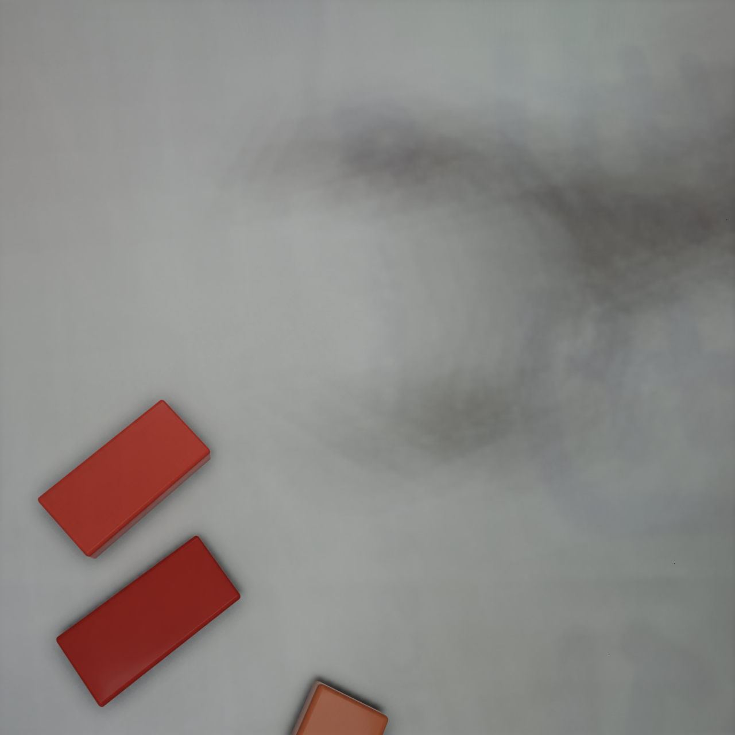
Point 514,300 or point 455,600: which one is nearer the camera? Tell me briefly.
Going with point 455,600.

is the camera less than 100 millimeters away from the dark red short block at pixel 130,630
Nope.

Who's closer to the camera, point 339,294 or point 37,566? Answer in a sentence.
It's point 37,566.

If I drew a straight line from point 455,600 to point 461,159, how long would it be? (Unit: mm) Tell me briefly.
Somewhere around 226 millimeters.

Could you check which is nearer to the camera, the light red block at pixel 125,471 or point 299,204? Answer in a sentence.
The light red block at pixel 125,471 is closer.

